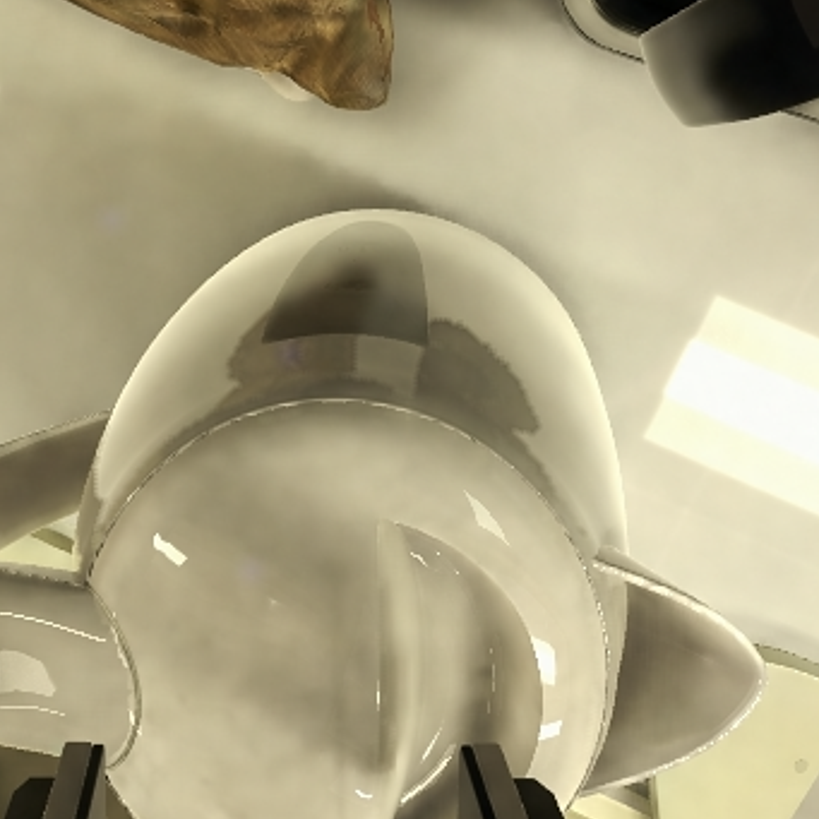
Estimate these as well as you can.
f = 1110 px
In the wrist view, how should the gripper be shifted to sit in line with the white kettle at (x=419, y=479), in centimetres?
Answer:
right: 2.5 and up: 5.1
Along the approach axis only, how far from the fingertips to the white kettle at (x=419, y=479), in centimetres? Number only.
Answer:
1.6
